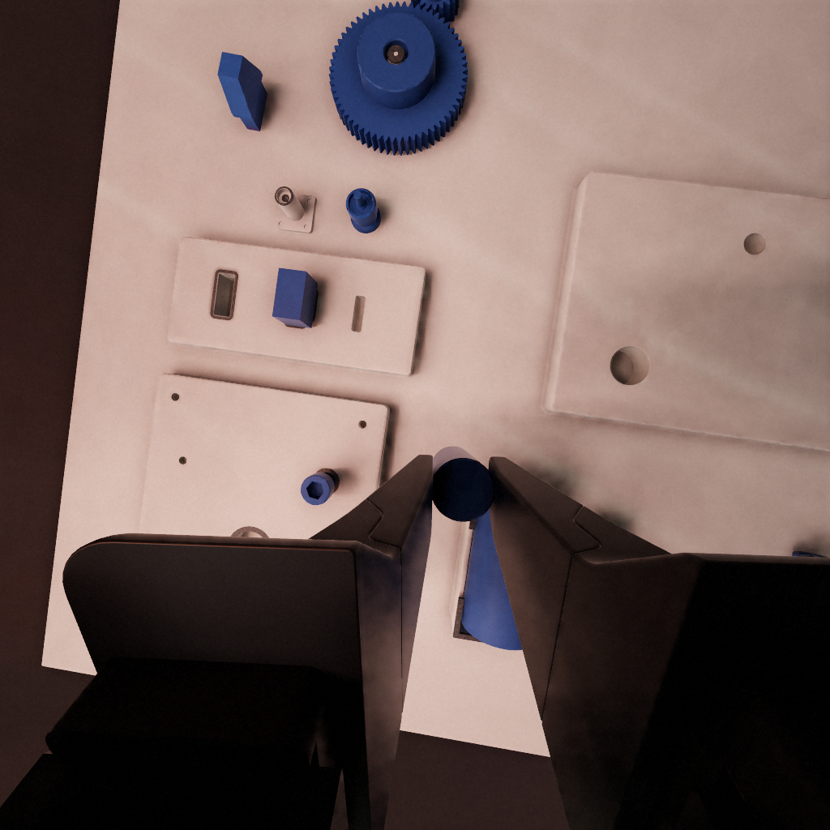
### Please work out how wide the blue rectangular block at (x=292, y=289) is. Answer in meters. Reply in plain English.
Width-wise, the blue rectangular block at (x=292, y=289) comes in at 0.019 m.

### Estimate, in the real 3D scene, the distance from the blue rectangular block at (x=292, y=289) to the small blue stepped cylinder at (x=367, y=215). Answer in meters. Reply in plain English.
The straight-line distance between the blue rectangular block at (x=292, y=289) and the small blue stepped cylinder at (x=367, y=215) is 0.048 m.

